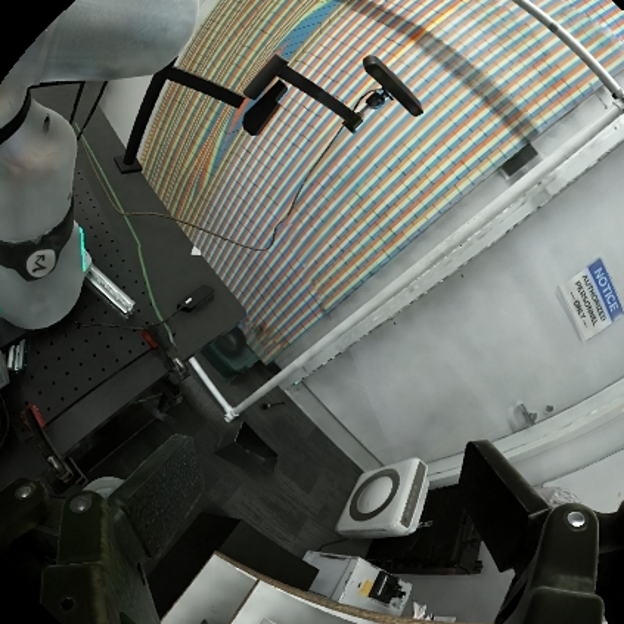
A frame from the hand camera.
Query: I'm aiming for the surface at column 55, row 230: left or right from here?
Result: left
Query: Relative to the gripper, how far over to the left or right is the surface at column 47, row 285? (in cm) Just the number. Use signs: + is right.
Result: -33.2
Query: How far are the pincers' tips from the surface at column 40, row 251? (in cm) Just the number.
Result: 32.3
Query: According to the camera on the gripper, do we move up or down to point at the surface at column 55, row 230?
Result: up
Query: Distance from the jaw tips to the surface at column 47, row 285 along the approach axis? (in cm) Just the number.
Result: 11.8
